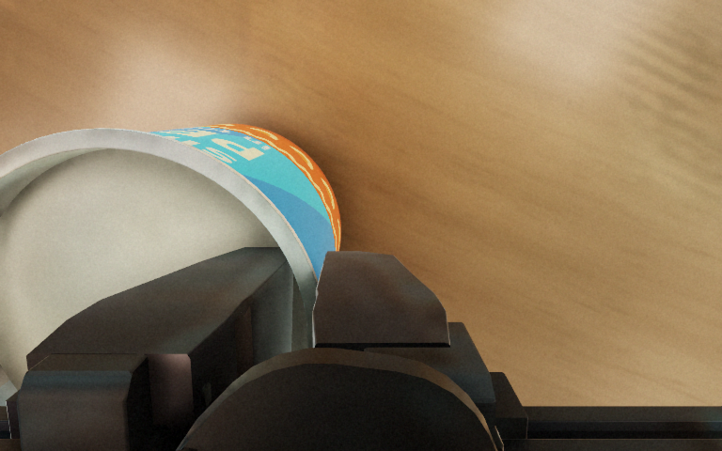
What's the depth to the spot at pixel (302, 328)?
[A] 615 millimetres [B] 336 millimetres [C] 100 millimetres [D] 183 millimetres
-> C
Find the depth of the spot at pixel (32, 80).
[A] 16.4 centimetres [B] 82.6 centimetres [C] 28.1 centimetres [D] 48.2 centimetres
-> A
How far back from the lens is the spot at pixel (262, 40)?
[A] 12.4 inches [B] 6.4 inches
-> B
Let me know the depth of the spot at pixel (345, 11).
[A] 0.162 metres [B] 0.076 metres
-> A
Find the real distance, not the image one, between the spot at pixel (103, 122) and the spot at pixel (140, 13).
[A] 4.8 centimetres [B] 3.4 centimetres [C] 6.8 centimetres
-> B
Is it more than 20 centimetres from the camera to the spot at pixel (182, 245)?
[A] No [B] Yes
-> A
